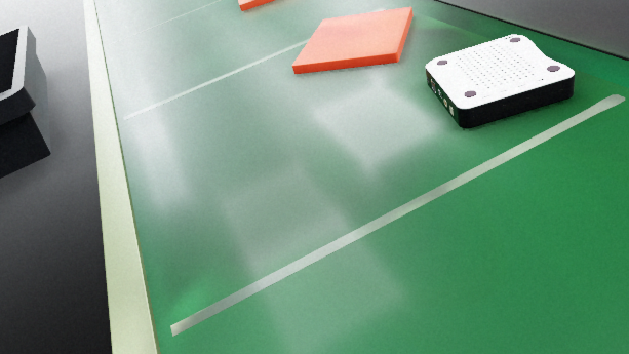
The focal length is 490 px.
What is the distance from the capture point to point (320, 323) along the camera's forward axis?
0.308 m

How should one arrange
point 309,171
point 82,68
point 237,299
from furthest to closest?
point 82,68, point 309,171, point 237,299

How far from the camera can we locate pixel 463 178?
0.378m

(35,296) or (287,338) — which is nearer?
(287,338)

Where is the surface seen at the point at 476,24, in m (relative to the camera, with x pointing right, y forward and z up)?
(0.195, 0.586, 0.184)

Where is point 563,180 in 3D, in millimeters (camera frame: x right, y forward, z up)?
(179, 348, -2)

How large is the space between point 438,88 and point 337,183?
139mm

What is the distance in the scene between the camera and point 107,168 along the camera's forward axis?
0.536 meters

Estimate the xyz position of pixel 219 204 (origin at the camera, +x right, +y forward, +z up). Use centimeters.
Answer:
(-8.6, 43.8, -2.5)

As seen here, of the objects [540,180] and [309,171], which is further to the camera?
[309,171]

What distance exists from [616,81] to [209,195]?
1.228ft

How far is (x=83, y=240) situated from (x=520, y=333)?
37.2 cm

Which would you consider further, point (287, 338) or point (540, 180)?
point (540, 180)

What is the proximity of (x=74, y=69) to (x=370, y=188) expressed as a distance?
0.712 meters

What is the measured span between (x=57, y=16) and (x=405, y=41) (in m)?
1.096

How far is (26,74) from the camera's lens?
2.023 ft

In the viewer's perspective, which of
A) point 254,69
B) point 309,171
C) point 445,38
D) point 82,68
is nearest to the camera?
point 309,171

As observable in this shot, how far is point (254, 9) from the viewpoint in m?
0.878

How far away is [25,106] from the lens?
0.563 m

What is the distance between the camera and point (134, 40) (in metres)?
0.932

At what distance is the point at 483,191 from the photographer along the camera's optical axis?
1.184ft

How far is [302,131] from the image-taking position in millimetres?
499

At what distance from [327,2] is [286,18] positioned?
74 millimetres
